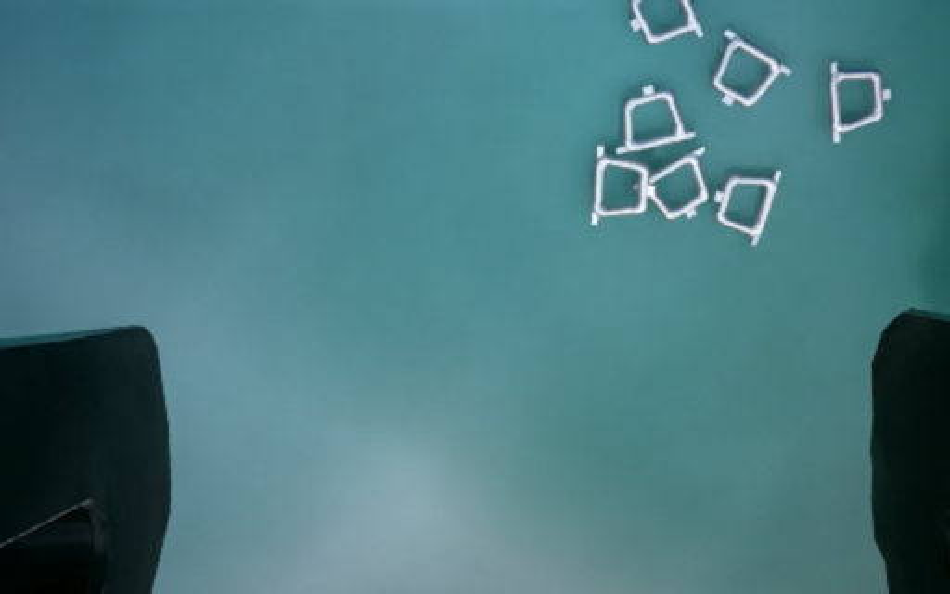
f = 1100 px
So if I just push forward from here, do I pass within 0.04 m of the spot at [655, 147]?
yes
What is the remaining forward travel for the fingers to reach the spot at [655, 147]?
0.098 m
Can you tell me the distance from the gripper's fingers to the spot at [811, 385]?
0.123 m
Where does the spot at [772, 448] sit, left or right, with respect to the gripper?
right
In gripper-forward terms, how far away is the spot at [772, 448] from the tips?
0.096 m
